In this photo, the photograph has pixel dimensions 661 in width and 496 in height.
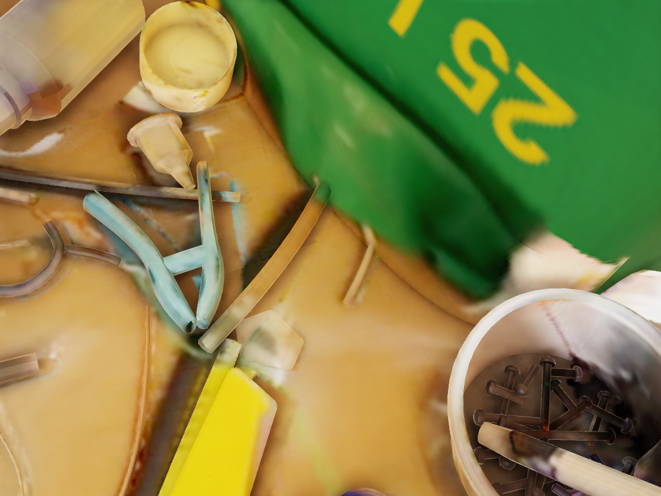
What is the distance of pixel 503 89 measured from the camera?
0.342m

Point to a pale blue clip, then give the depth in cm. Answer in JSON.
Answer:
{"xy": [177, 310], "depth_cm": 36.2}

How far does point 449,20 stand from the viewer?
1.139 ft

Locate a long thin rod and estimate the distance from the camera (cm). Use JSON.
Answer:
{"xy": [40, 176], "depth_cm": 38.6}

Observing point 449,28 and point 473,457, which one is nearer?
point 473,457

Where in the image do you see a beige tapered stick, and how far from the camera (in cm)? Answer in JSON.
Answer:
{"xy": [559, 459], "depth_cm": 33.9}

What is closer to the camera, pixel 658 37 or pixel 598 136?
pixel 658 37

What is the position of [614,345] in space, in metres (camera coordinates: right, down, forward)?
(0.113, 0.039, 0.374)

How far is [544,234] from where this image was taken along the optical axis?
35.7 cm

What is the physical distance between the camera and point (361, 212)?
401 millimetres

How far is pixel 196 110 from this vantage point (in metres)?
0.419

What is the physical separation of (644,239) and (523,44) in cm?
9.3

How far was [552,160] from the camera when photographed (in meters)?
0.340

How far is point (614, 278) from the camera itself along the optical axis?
38.4 cm

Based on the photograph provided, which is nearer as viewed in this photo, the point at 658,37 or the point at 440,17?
the point at 658,37

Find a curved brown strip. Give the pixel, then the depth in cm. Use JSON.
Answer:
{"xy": [244, 301], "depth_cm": 37.3}

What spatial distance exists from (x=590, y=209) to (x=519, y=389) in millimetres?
77

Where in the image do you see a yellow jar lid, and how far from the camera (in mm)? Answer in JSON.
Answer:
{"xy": [203, 45], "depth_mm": 436}

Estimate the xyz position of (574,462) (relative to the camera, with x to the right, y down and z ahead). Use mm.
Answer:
(88, 77, 337)

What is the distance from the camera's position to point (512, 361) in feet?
1.271

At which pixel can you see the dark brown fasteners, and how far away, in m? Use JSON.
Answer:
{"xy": [547, 384], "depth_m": 0.374}

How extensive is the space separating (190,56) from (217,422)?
6.98 inches

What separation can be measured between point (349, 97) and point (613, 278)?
0.132m
